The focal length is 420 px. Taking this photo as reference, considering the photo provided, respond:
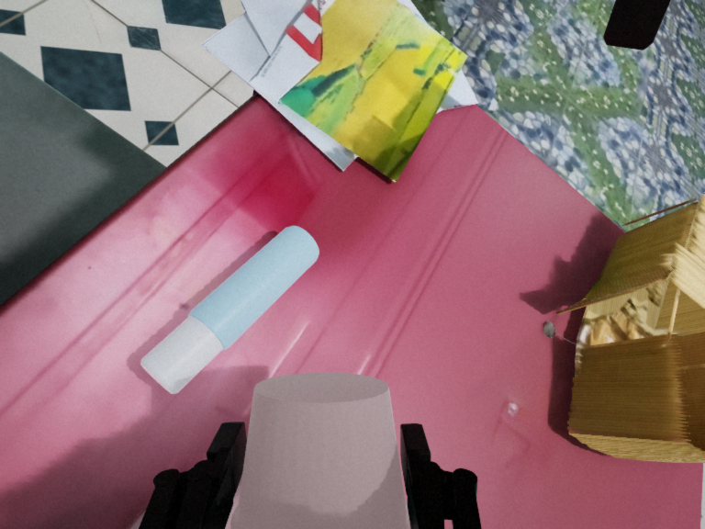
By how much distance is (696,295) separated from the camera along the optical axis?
0.275 meters

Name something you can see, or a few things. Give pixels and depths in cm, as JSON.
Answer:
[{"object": "paper sheets", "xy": [360, 84], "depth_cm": 31.9}]

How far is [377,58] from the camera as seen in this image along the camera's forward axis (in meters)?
0.337

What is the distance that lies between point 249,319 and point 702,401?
312 mm

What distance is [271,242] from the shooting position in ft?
0.756

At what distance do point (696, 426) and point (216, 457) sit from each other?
0.318 m

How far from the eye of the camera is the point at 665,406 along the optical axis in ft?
0.815

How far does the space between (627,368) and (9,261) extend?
56.7 centimetres

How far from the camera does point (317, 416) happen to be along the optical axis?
13.3 centimetres

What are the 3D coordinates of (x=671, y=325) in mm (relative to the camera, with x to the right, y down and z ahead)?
(202, 39, 264)

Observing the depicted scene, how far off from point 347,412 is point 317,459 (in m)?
0.017

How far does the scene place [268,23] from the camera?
12.02 inches

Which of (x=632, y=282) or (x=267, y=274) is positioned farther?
(x=632, y=282)

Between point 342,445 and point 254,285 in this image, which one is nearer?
point 342,445

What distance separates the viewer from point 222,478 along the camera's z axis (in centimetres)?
13.6

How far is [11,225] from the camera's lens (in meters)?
0.445

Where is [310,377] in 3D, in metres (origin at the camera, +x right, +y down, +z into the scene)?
(-0.017, 0.047, 0.172)

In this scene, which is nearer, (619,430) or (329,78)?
(619,430)
